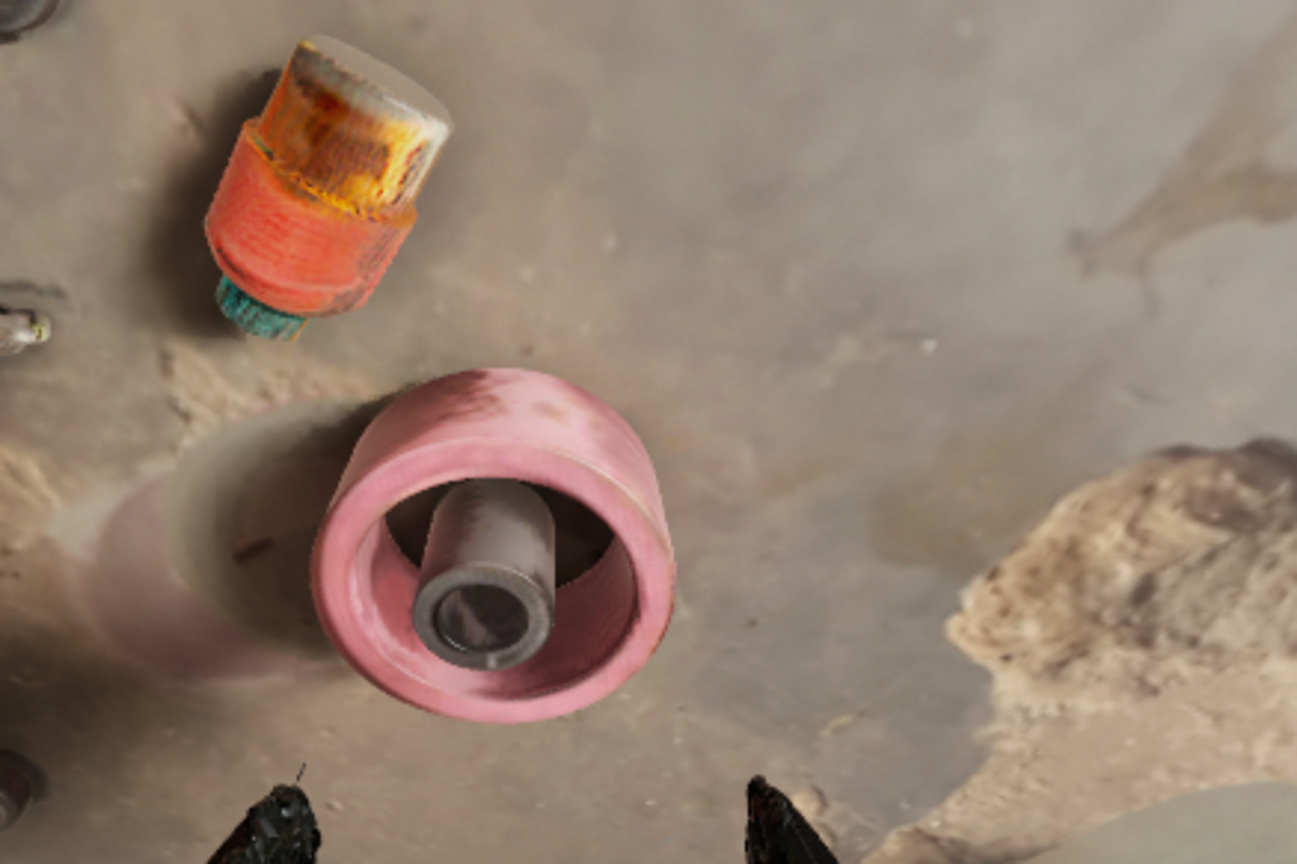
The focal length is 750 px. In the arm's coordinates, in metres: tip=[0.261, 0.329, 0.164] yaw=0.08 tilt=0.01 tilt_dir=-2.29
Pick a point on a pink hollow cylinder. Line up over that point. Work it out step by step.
Pink hollow cylinder: pixel (609, 595)
Where the gripper would land: (536, 481)
Offset right in the picture ≈ 0.016 m
Offset up in the picture ≈ -0.018 m
Picture right, in the arm's axes = (cos(yaw), sin(yaw)) = (cos(0.08), sin(0.08)) = (0.997, 0.080)
Picture up, in the arm's axes = (-sin(yaw), cos(yaw)) = (-0.080, 0.997)
Move = offset right × picture right + offset up × picture up = 0.016 × (0.997, 0.080) + (-0.018) × (-0.080, 0.997) = (0.017, -0.017) m
New position = tip + move = (0.261, 0.329) + (0.017, -0.017) = (0.278, 0.312) m
Distance to move = √(0.017² + (-0.017)²) = 0.024 m
Lined up already (within 0.02 m)? 0.024 ≥ 0.02, so no
